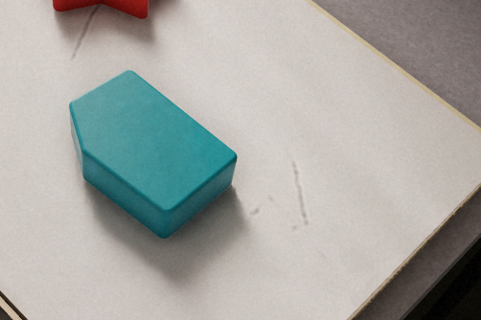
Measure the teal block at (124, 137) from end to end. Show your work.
True size ≈ 6.2 cm
Opposite edges: (75, 98), (207, 204)
Apparent size = √((207 − 75)² + (204 − 98)²) = 169 px
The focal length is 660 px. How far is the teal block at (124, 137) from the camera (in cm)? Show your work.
Distance = focal length × true size ÷ apparent size = 660 × 6.2 ÷ 169 = 24.2 cm
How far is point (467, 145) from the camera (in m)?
0.307
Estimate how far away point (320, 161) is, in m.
0.279
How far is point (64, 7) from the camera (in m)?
0.293
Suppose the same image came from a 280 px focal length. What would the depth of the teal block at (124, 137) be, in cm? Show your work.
Distance = focal length × true size ÷ apparent size = 280 × 6.2 ÷ 169 = 10.3 cm
